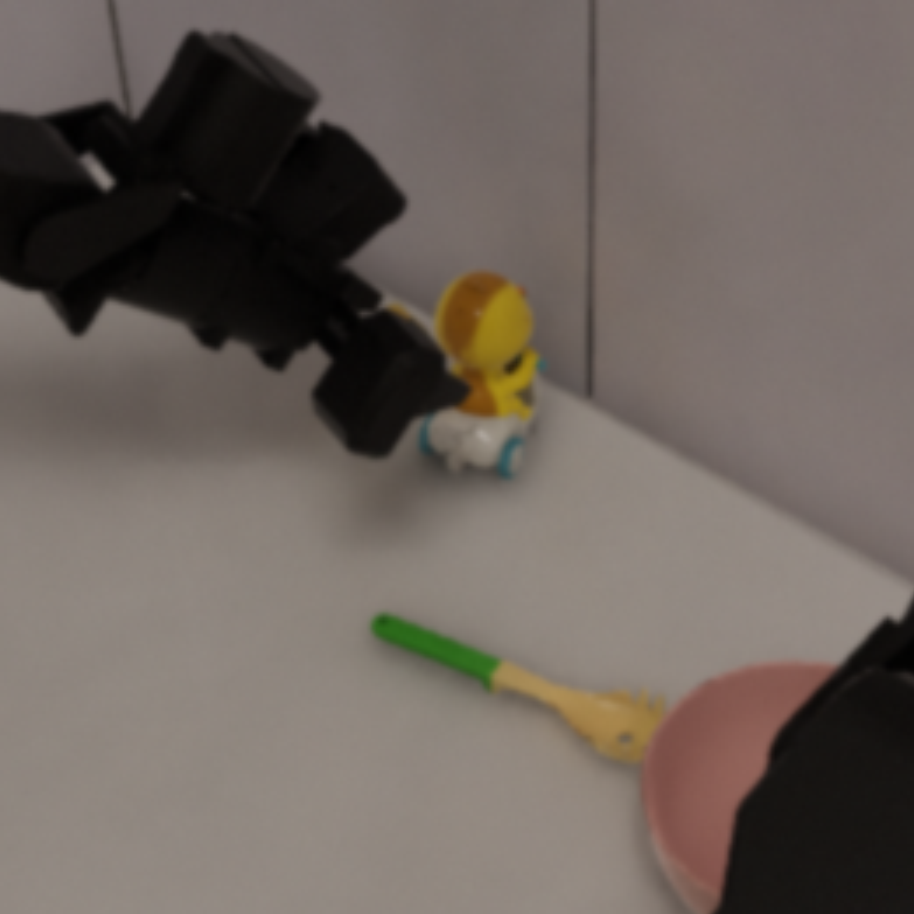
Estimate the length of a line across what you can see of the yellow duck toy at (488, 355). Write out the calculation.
Physical span ≈ 11.2 cm
Endpoints: (475, 465), (498, 273)
Span in the image = sqrt((498 - 475)^2 + (465 - 273)^2) = 193 px
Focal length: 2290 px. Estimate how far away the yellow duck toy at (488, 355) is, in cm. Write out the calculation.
Depth = focal length * physical span / span in the image = 2290 * 11.2 / 193 = 132.9 cm
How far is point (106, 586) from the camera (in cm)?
123.5
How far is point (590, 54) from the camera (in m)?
1.195
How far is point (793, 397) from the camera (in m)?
1.223
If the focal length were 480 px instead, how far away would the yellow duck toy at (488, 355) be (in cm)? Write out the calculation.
Depth = focal length * physical span / span in the image = 480 * 11.2 / 193 = 27.9 cm
